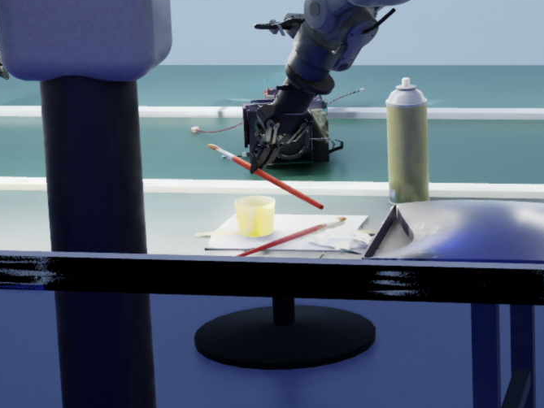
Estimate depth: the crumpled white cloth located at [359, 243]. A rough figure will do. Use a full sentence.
Judging by eye, the crumpled white cloth located at [359, 243] is 336 centimeters from the camera.
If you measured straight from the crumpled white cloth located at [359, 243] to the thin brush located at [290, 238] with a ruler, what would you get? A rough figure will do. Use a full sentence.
The vector from the crumpled white cloth located at [359, 243] to the thin brush located at [290, 238] has a length of 11 centimeters.
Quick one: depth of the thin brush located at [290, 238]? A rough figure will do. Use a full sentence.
From the viewpoint of this photo, the thin brush located at [290, 238] is 341 centimeters away.
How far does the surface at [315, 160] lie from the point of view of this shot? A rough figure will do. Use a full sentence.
In camera coordinates, the surface at [315, 160] has a depth of 387 centimeters.
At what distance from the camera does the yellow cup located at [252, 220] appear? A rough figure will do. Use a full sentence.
The yellow cup located at [252, 220] sits 343 centimeters from the camera.
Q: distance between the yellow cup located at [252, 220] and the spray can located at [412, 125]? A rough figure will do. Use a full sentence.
Between the yellow cup located at [252, 220] and the spray can located at [412, 125], the distance is 31 centimeters.
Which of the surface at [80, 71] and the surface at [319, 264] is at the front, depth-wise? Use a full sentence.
Of the surface at [80, 71] and the surface at [319, 264], nearest the camera position is the surface at [319, 264].
